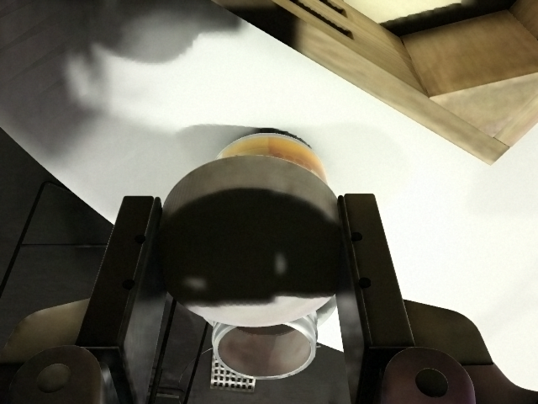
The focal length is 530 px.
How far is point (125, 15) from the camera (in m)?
0.202
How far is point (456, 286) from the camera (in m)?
0.298
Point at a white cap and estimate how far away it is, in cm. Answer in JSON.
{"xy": [285, 231], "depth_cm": 10.1}
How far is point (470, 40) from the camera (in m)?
0.185
